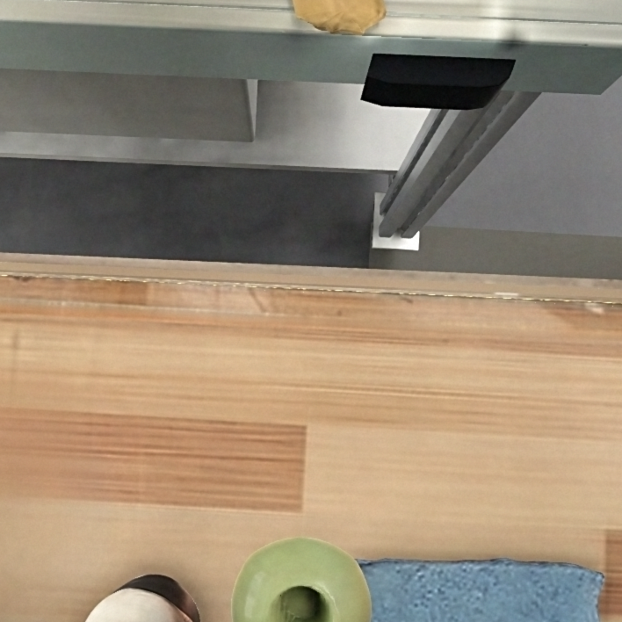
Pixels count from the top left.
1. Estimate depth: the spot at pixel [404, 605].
19.7 cm or so.
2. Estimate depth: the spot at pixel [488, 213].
75.3 cm or so.
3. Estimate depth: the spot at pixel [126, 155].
56.6 cm or so.
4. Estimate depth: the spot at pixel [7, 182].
73.2 cm or so.
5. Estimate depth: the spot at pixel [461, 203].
75.3 cm or so.
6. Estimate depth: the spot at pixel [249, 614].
9.6 cm or so.
